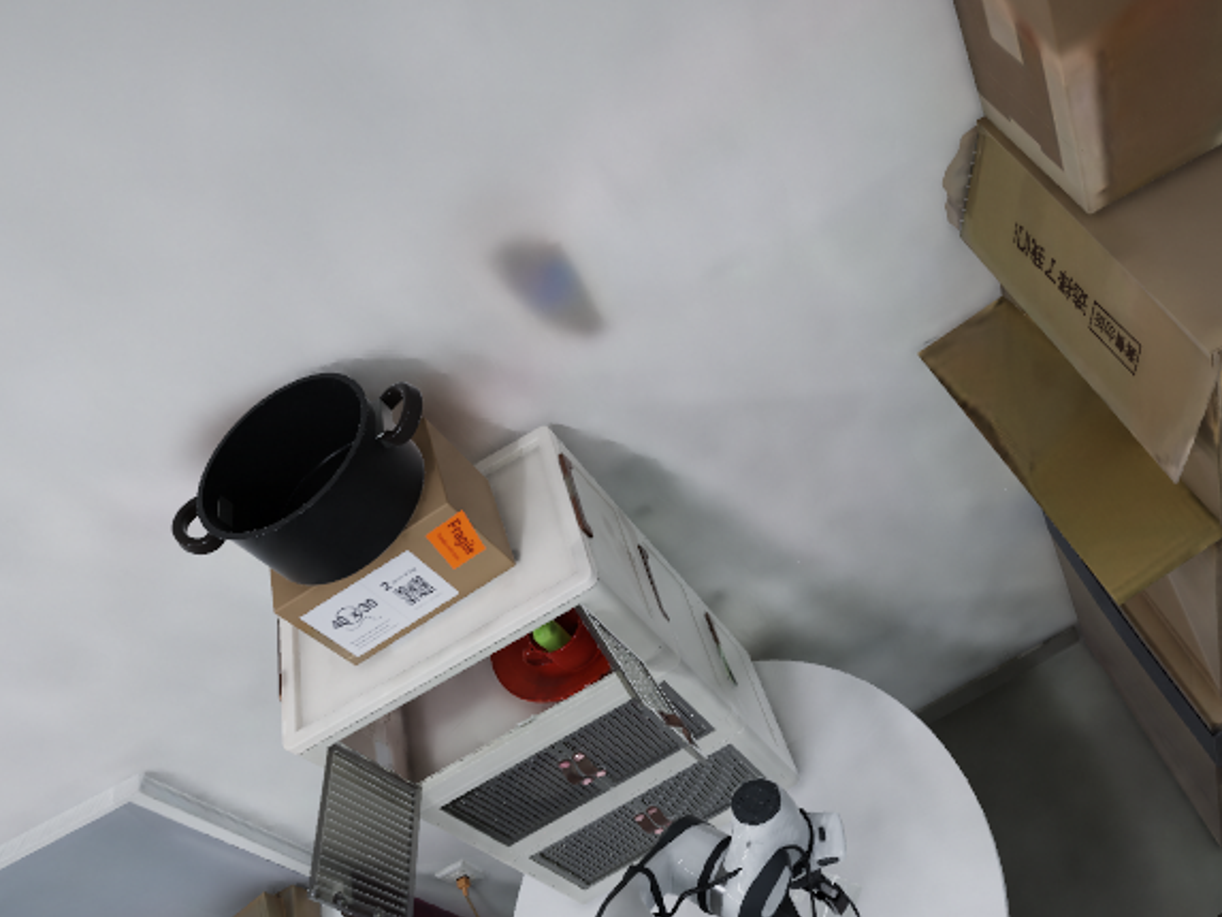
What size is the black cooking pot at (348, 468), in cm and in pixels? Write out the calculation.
Real size ≈ 25.3 cm
Edge pixels: (278, 573), (334, 373)
Apparent size = √((334 − 278)² + (573 − 373)²) = 208 px
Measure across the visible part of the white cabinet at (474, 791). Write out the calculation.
Real size ≈ 71.3 cm
Edge pixels: (341, 910), (696, 595)
Apparent size = √((696 − 341)² + (910 − 595)²) = 475 px
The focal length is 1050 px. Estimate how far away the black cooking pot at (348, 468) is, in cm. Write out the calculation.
Depth = focal length × real size / apparent size = 1050 × 25.3 / 208 = 127.7 cm
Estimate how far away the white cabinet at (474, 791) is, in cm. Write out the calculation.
Depth = focal length × real size / apparent size = 1050 × 71.3 / 475 = 157.6 cm
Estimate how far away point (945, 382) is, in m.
1.691
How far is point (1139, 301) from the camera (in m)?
1.243
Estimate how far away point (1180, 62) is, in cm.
119.9
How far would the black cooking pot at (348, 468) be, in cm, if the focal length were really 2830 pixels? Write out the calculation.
Depth = focal length × real size / apparent size = 2830 × 25.3 / 208 = 344.2 cm
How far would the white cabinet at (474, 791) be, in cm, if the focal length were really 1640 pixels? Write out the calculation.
Depth = focal length × real size / apparent size = 1640 × 71.3 / 475 = 246.2 cm
